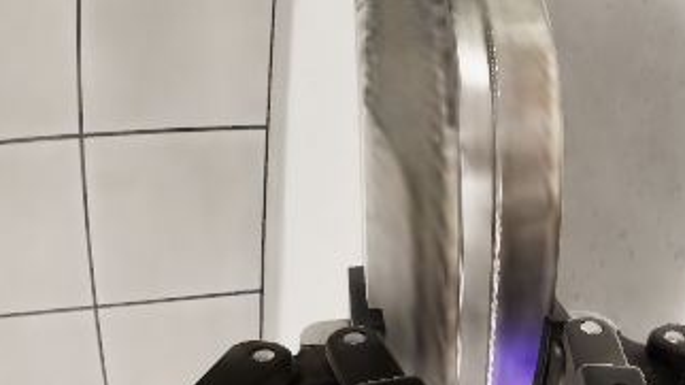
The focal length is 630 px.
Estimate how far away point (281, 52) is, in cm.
60.8
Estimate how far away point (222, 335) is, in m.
0.766
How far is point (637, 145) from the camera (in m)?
0.205
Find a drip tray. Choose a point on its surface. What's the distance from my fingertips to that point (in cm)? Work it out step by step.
Where the fingertips would meet: at (436, 295), depth: about 17.4 cm
Drip tray: at (464, 111), depth: about 12.6 cm
Ahead = object depth - fingertip depth = 12.6 - 17.4 = -4.8 cm
Right of the fingertips: about -0.2 cm
Down from the fingertips: about -4.0 cm
Total distance = sqrt(ahead^2 + right^2 + down^2) = sqrt((-4.8)^2 + (-0.2)^2 + (-4.0)^2) = 6.3 cm
